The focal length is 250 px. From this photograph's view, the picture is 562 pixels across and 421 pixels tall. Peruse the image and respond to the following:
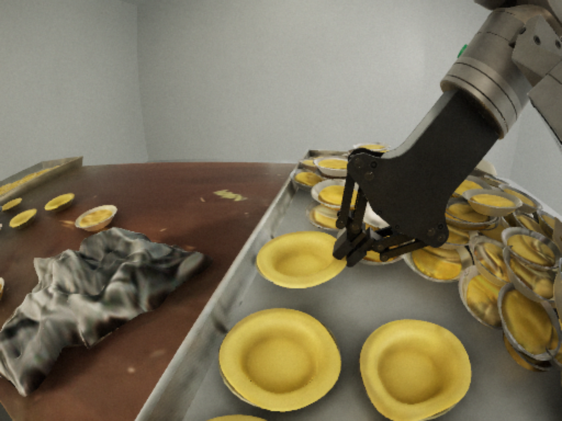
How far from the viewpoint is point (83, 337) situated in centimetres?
13.8

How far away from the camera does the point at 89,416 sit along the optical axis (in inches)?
3.57

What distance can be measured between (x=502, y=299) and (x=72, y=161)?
109.1 cm

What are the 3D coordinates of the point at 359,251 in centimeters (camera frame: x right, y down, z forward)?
(5.7, 3.0, 17.6)

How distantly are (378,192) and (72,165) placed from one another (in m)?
0.980

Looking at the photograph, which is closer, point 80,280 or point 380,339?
point 380,339

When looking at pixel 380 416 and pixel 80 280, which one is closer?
pixel 380 416

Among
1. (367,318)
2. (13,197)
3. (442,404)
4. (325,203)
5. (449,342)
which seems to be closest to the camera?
(442,404)

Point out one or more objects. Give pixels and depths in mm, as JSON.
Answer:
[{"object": "pastry shell", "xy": [301, 250], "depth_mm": 228}, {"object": "mold", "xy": [538, 318], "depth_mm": 106}, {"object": "filled oval dish", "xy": [541, 289], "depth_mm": 115}, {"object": "grey cloth", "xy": [142, 280], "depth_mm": 185}]

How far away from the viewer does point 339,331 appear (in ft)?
0.546

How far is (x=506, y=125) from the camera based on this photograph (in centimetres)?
10.4

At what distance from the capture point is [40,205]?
409 millimetres

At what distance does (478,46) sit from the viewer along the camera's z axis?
0.324 feet

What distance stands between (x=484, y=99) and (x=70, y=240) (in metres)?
0.472

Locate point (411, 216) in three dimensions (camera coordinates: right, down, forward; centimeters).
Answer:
(8.5, 0.4, 15.2)

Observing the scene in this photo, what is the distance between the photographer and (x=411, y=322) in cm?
14.7

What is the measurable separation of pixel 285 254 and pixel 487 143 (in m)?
0.184

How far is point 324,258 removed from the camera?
0.213m
